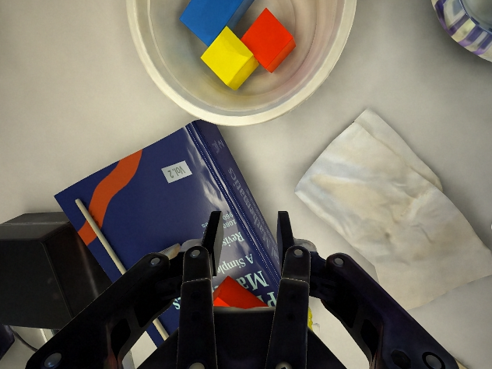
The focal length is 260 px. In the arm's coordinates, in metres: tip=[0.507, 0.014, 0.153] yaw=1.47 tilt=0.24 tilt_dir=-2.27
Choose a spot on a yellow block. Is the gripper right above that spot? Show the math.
Yellow block: at (234, 57)
Where the gripper would land: (270, 180)
Offset right in the image ≈ -0.022 m
Offset up in the image ≈ 0.108 m
Image right, in the arm's axes = (cos(yaw), sin(yaw)) = (cos(1.47), sin(1.47)) = (0.101, 0.995)
Image up, in the arm's axes = (-sin(yaw), cos(yaw)) = (-0.995, 0.101)
Move = offset right * image right + offset up * image up = -0.022 * (0.101, 0.995) + 0.108 * (-0.995, 0.101) = (-0.110, -0.011) m
Goal = tip + move = (0.507, 0.014) + (-0.110, -0.011) = (0.397, 0.003) m
Length of the move = sqrt((-0.110)^2 + (-0.011)^2) = 0.111 m
Lined up (within 0.02 m)? 0.111 >= 0.02, so no
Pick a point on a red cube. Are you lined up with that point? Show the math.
Red cube: at (268, 39)
Where the gripper would land: (270, 180)
Offset right in the image ≈ 0.003 m
Offset up in the image ≈ 0.121 m
Image right, in the arm's axes = (cos(yaw), sin(yaw)) = (cos(1.47), sin(1.47)) = (0.101, 0.995)
Image up, in the arm's axes = (-sin(yaw), cos(yaw)) = (-0.995, 0.101)
Move = offset right * image right + offset up * image up = 0.003 * (0.101, 0.995) + 0.121 * (-0.995, 0.101) = (-0.120, 0.015) m
Goal = tip + move = (0.507, 0.014) + (-0.120, 0.015) = (0.387, 0.029) m
Length of the move = sqrt((-0.120)^2 + 0.015^2) = 0.121 m
Lined up (within 0.02 m)? 0.121 >= 0.02, so no
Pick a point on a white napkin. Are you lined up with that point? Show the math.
White napkin: at (397, 229)
Where the gripper would land: (270, 180)
Offset right in the image ≈ 0.121 m
Offset up in the image ≈ -0.036 m
Image right, in the arm's axes = (cos(yaw), sin(yaw)) = (cos(1.47), sin(1.47)) = (0.101, 0.995)
Image up, in the arm's axes = (-sin(yaw), cos(yaw)) = (-0.995, 0.101)
Move = offset right * image right + offset up * image up = 0.121 * (0.101, 0.995) + (-0.036) * (-0.995, 0.101) = (0.048, 0.117) m
Goal = tip + move = (0.507, 0.014) + (0.048, 0.117) = (0.555, 0.131) m
Length of the move = sqrt(0.048^2 + 0.117^2) = 0.126 m
Lined up (within 0.02 m)? 0.126 >= 0.02, so no
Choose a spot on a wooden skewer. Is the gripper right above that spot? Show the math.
Wooden skewer: at (120, 264)
Where the gripper would land: (270, 180)
Offset right in the image ≈ -0.152 m
Offset up in the image ≈ -0.088 m
Image right, in the arm's axes = (cos(yaw), sin(yaw)) = (cos(1.47), sin(1.47)) = (0.101, 0.995)
Image up, in the arm's axes = (-sin(yaw), cos(yaw)) = (-0.995, 0.101)
Move = offset right * image right + offset up * image up = -0.152 * (0.101, 0.995) + (-0.088) * (-0.995, 0.101) = (0.072, -0.160) m
Goal = tip + move = (0.507, 0.014) + (0.072, -0.160) = (0.579, -0.146) m
Length of the move = sqrt(0.072^2 + (-0.160)^2) = 0.175 m
Lined up (within 0.02 m)? 0.175 >= 0.02, so no
